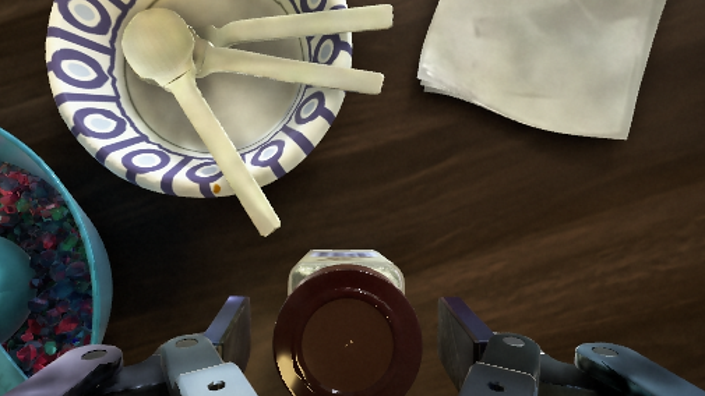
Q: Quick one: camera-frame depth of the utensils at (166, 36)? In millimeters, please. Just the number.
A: 222
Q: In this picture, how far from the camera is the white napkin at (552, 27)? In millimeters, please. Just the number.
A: 234
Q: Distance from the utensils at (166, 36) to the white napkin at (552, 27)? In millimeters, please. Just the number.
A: 209
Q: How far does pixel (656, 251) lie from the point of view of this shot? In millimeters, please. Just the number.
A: 240
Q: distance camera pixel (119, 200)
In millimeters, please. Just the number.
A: 231
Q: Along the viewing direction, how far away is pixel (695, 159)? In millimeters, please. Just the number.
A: 244
